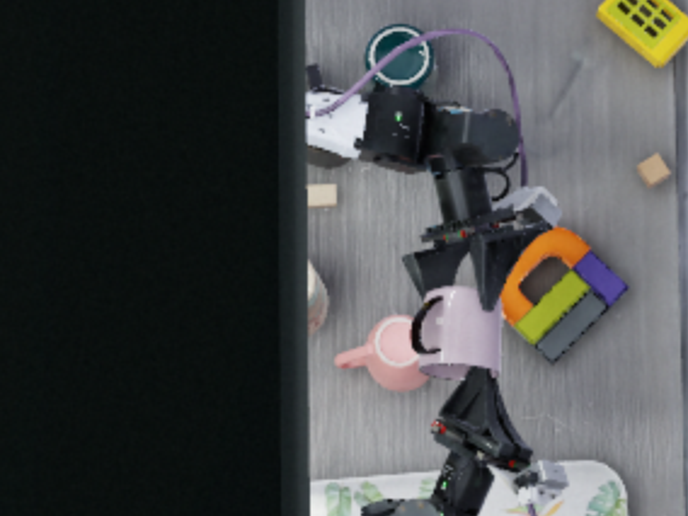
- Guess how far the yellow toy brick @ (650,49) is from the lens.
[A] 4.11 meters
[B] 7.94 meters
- A
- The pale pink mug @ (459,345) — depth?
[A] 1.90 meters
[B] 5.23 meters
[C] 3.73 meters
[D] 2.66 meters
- C
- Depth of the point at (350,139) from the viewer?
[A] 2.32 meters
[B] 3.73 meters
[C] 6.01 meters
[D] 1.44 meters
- B
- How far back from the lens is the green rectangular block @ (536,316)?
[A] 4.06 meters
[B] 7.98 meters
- A
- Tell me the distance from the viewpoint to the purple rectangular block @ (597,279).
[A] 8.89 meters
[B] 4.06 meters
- B
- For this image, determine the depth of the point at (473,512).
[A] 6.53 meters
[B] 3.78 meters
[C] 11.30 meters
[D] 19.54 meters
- B
